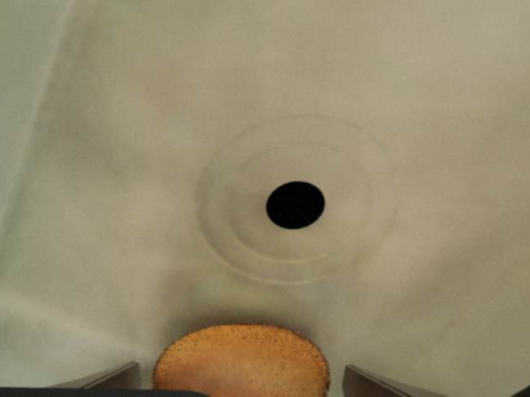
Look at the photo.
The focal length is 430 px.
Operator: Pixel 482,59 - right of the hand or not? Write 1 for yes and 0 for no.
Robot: 1
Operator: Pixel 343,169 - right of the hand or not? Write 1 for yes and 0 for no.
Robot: 1
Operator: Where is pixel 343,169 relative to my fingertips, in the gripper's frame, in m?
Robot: 0.030 metres right; 0.074 metres up; 0.013 metres forward.
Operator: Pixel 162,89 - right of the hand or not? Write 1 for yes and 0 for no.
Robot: 0
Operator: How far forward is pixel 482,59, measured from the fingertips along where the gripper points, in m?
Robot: 0.010 metres.
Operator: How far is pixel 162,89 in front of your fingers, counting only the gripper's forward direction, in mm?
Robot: 9 millimetres.
